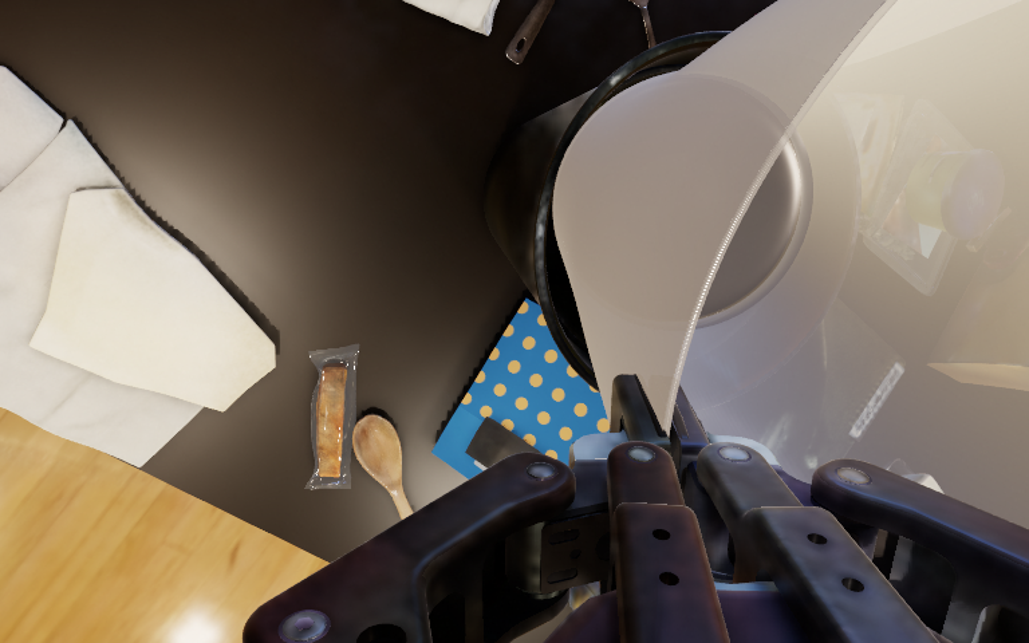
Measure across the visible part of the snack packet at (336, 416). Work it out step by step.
Real size ≈ 4.5 cm
Endpoints: (310, 416), (356, 417)
Size in pixels = √((356 - 310)² + (417 - 416)²) = 46 px
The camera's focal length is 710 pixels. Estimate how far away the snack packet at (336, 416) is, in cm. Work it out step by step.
Distance = focal length · real size / size in pixels = 710 · 4.5 / 46 = 69.5 cm
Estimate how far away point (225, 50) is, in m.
0.609
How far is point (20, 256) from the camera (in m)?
0.583
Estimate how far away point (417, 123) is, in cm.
68.5
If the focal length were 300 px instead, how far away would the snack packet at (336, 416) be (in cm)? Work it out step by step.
Distance = focal length · real size / size in pixels = 300 · 4.5 / 46 = 29.3 cm
